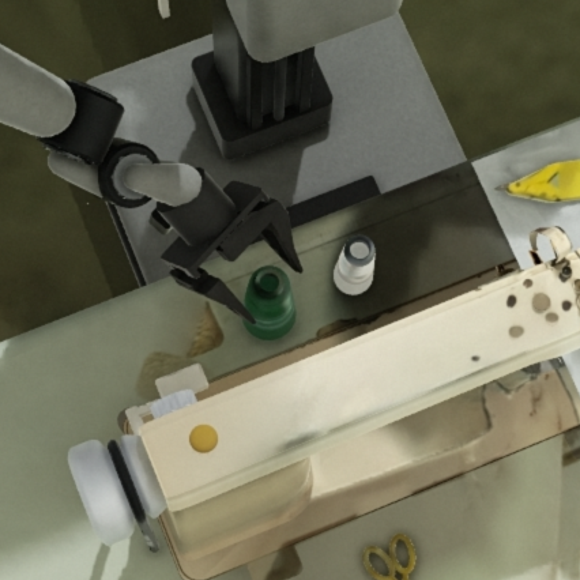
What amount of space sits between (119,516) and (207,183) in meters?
0.31

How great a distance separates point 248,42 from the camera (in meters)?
1.67

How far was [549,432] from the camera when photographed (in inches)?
65.41

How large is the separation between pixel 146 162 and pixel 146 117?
84.7 cm

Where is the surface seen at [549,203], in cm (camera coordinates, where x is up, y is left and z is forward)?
(8.8, -26.5, 172.1)

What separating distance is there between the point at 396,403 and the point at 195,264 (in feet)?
0.73

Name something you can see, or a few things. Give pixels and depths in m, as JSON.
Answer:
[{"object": "green thread cone", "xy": [270, 287], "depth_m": 1.595}, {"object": "handwheel", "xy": [89, 477], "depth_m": 1.435}, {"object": "white thread spool", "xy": [346, 278], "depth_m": 1.638}, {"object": "cream sewing machine", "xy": [321, 425], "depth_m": 1.439}]

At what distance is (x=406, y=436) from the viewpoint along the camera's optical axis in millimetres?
1657

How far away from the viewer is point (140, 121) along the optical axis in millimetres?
2307

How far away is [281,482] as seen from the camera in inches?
61.05

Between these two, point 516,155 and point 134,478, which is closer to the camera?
point 134,478

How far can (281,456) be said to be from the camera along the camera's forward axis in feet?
4.72

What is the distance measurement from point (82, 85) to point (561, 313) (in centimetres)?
45.9

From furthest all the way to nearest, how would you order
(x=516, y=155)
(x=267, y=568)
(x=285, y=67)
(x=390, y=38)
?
1. (x=390, y=38)
2. (x=285, y=67)
3. (x=516, y=155)
4. (x=267, y=568)

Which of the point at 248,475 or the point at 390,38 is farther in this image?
the point at 390,38

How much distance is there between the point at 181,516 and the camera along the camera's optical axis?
152.1 cm

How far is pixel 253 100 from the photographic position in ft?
6.93

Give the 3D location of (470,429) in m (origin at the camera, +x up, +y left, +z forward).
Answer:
(-0.137, -0.178, 1.661)
